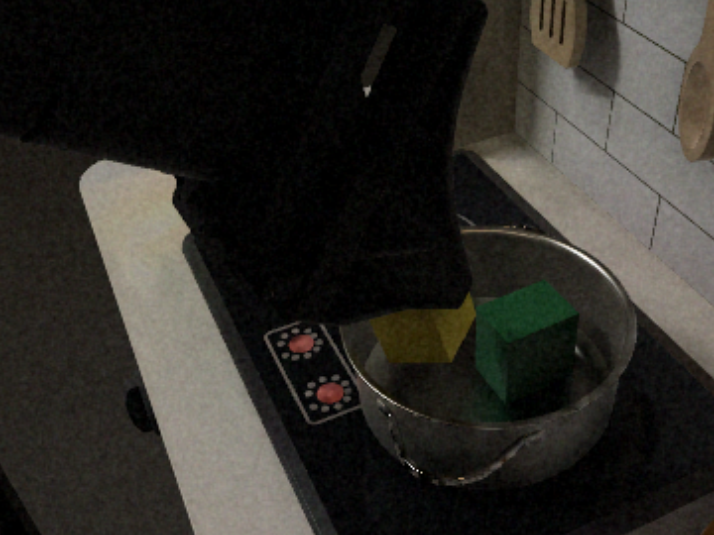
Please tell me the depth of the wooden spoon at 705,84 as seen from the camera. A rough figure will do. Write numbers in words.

Thirty-six centimetres.

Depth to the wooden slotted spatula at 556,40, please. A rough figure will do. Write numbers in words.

Forty-five centimetres.

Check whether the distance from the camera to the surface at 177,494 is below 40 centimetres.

No.

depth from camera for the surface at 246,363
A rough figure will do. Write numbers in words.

Forty-two centimetres.

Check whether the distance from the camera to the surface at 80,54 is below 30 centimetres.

Yes.

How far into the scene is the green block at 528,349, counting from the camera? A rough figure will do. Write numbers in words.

Thirty-six centimetres.

